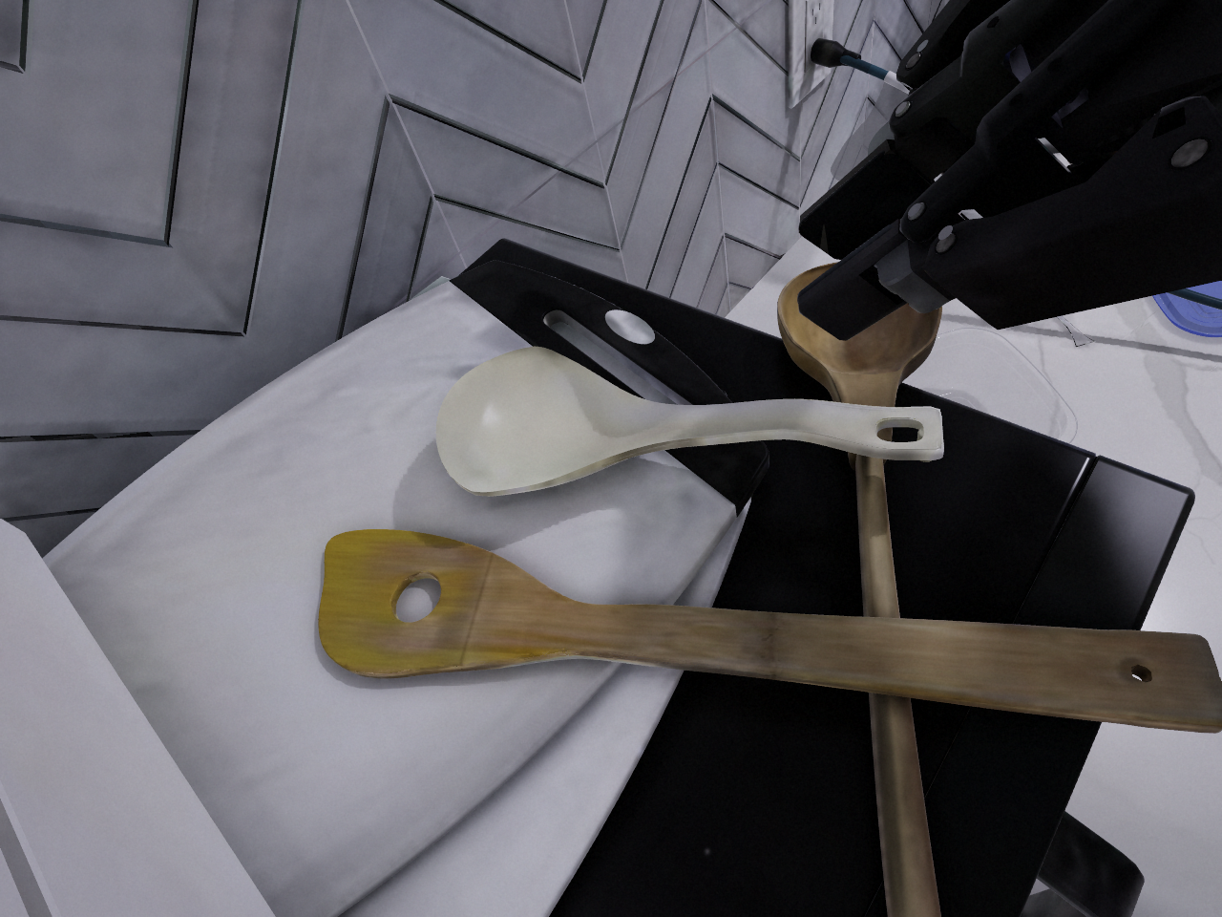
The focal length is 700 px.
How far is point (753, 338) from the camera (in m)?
0.344
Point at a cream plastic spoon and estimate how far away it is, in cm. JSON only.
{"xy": [547, 398], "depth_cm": 31.1}
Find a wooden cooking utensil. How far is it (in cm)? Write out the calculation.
Location: (959, 671)
Edges: (320, 599), (1214, 658)
Apparent size = √((1214 - 320)² + (658 - 599)²) = 896 px
Actual size ≈ 29.4 cm
Depth = focal length · actual size / apparent size = 700 · 29.4 / 896 = 23.0 cm
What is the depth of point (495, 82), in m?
0.456
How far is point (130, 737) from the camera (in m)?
0.211
